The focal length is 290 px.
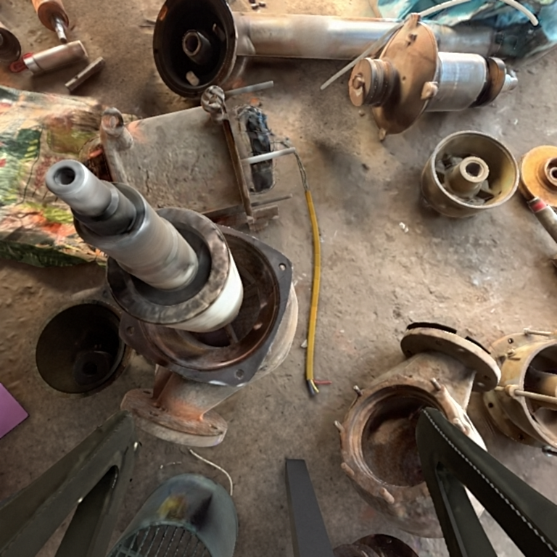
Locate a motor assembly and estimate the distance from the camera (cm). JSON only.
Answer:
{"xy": [388, 86], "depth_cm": 73.6}

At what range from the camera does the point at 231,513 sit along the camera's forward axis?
629 mm

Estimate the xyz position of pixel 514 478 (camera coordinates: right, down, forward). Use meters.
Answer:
(0.053, 0.045, 0.065)

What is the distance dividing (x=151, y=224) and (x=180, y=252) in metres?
0.047

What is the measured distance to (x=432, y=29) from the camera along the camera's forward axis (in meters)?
0.858

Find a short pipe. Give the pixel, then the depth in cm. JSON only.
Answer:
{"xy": [93, 67], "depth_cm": 89.5}

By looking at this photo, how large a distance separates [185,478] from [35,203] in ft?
2.686

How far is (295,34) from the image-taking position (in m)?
0.855

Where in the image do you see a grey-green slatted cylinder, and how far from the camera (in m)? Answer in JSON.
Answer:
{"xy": [202, 503], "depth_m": 0.572}

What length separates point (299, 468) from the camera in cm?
62.6

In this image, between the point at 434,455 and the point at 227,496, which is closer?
the point at 434,455

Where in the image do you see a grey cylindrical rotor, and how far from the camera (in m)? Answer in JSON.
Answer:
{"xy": [178, 273], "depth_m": 0.215}

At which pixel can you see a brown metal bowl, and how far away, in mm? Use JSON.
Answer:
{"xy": [465, 184], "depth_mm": 759}

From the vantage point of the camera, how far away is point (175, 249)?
0.196 metres

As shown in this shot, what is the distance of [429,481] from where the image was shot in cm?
8.6

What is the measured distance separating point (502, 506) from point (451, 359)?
0.635m

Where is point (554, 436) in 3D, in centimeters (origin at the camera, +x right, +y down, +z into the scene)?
(60.2, 34.4, 63.0)

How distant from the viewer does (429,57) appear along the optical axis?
67.1 cm

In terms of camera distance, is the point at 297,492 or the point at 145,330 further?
the point at 297,492

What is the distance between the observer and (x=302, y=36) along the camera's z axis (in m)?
0.858

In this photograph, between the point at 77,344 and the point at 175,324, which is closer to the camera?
the point at 175,324

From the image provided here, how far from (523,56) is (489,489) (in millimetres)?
1360
